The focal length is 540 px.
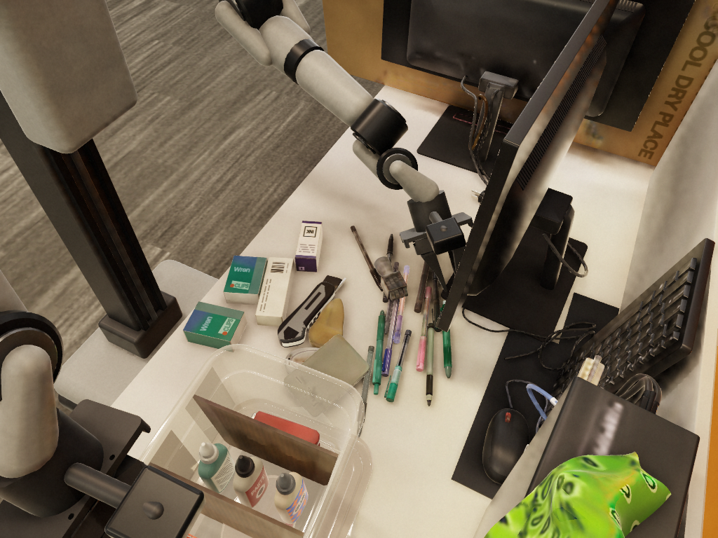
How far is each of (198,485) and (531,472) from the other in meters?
0.34

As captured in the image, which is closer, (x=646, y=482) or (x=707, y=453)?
(x=646, y=482)

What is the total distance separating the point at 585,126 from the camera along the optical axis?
1050 millimetres

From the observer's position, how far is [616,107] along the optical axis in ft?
3.07

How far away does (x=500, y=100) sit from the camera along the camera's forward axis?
0.96 meters

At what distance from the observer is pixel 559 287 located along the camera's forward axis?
85.8 cm

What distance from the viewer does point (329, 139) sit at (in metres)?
2.28

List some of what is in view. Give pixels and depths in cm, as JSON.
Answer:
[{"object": "teal glue bottle", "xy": [219, 481], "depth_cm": 63.0}]

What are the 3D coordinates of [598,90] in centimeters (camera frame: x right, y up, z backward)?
(40.2, 30.1, -90.8)

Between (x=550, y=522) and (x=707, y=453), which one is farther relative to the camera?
(x=707, y=453)

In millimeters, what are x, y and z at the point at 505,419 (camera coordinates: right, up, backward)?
(189, -194, -698)

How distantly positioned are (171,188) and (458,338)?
5.221 feet

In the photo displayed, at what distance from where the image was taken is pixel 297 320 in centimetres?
79.7

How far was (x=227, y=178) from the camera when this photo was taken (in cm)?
211.5

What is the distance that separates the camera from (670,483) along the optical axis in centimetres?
34.1

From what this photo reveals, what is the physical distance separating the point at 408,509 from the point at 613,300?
1.513ft

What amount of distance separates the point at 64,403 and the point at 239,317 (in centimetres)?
90.2

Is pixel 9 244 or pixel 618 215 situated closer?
pixel 618 215
